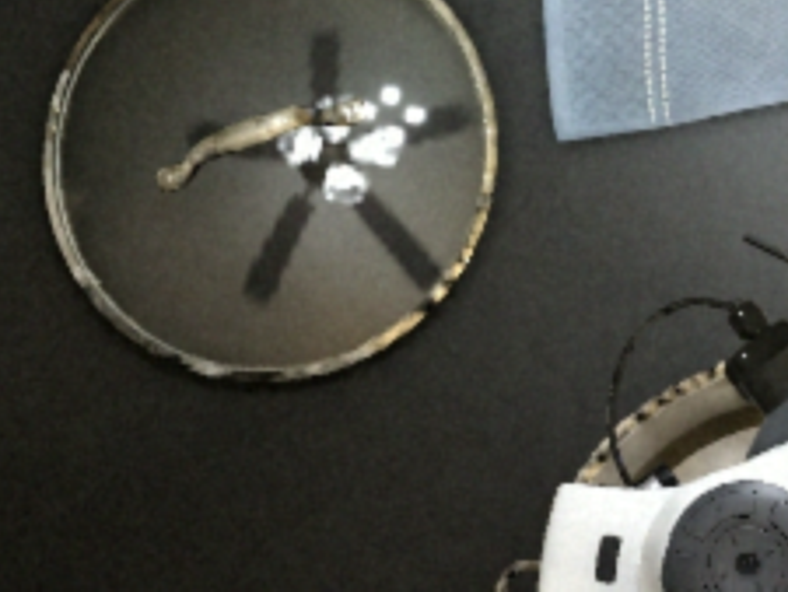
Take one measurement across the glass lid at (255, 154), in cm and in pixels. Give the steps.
True size ~ 25.1 cm
Edge pixels: (46, 154), (496, 154)
Size in the image = 496 - 46 = 450 px
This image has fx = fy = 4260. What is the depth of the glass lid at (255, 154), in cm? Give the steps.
Depth = focal length * true size / size in the image = 4260 * 25.1 / 450 = 237.6 cm
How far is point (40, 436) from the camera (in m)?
2.341
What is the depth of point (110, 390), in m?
2.341
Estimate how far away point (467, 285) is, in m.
2.323
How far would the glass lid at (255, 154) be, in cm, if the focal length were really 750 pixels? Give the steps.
Depth = focal length * true size / size in the image = 750 * 25.1 / 450 = 41.8 cm
